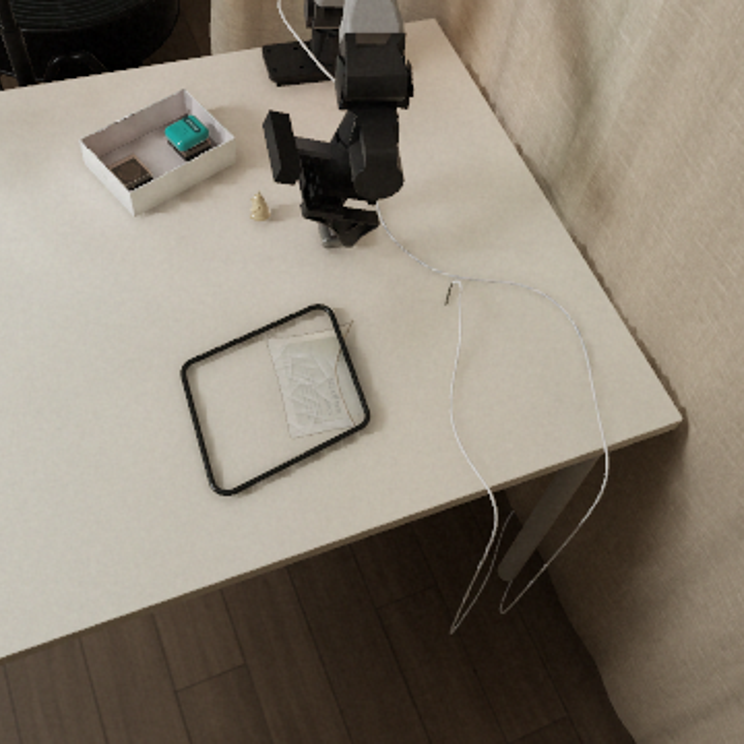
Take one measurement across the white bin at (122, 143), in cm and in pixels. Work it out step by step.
Real size: about 17.5 cm
Edge pixels: (101, 180), (218, 122)
Size in pixels = sqrt((218 - 101)^2 + (180 - 122)^2) = 131 px
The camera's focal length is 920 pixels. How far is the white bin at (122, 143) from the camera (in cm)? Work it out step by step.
Distance from the camera = focal length * real size / size in pixels = 920 * 17.5 / 131 = 122.9 cm
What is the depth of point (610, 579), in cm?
152.9
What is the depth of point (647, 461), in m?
1.309
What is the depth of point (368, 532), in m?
1.043
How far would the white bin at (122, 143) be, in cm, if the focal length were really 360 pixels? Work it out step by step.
Distance from the camera = focal length * real size / size in pixels = 360 * 17.5 / 131 = 48.1 cm
